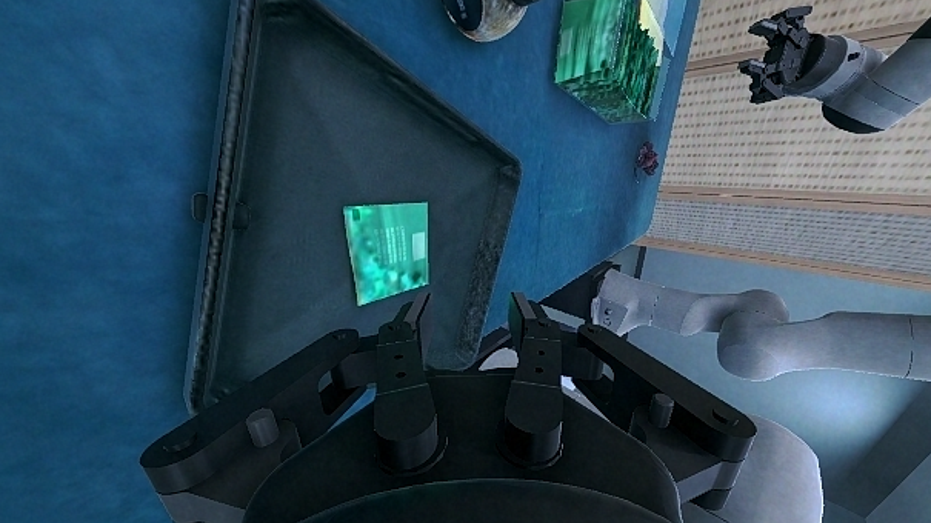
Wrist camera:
Shift the hand to face the green tea sachet seen at (x=590, y=28): how much over and up or down?
(A) 15.9 cm to the left, 25.3 cm down
(B) 15.9 cm to the right, 25.3 cm down
(C) 15.9 cm to the right, 25.3 cm up
(D) 15.9 cm to the left, 25.3 cm up
(C) 15.9 cm to the right, 25.3 cm up
Shift the hand to face the clear box seen at (x=607, y=94): how much over and up or down?
(A) 20.5 cm to the left, 19.1 cm up
(B) 20.5 cm to the left, 19.1 cm down
(C) 20.5 cm to the right, 19.1 cm down
(D) 20.5 cm to the right, 19.1 cm up
(D) 20.5 cm to the right, 19.1 cm up
Shift the hand to face pixel (x=74, y=154): how much over and up or down?
(A) 19.8 cm to the left, 7.9 cm down
(B) 19.8 cm to the right, 7.9 cm down
(C) 19.8 cm to the left, 7.9 cm up
(D) 19.8 cm to the right, 7.9 cm up
(C) 19.8 cm to the left, 7.9 cm up
Shift the hand to face pixel (x=110, y=408): how much over and up or down?
(A) 22.5 cm to the right, 6.5 cm down
(B) 22.5 cm to the right, 6.5 cm up
(C) 22.5 cm to the left, 6.5 cm down
(D) 22.5 cm to the left, 6.5 cm up
(C) 22.5 cm to the left, 6.5 cm down
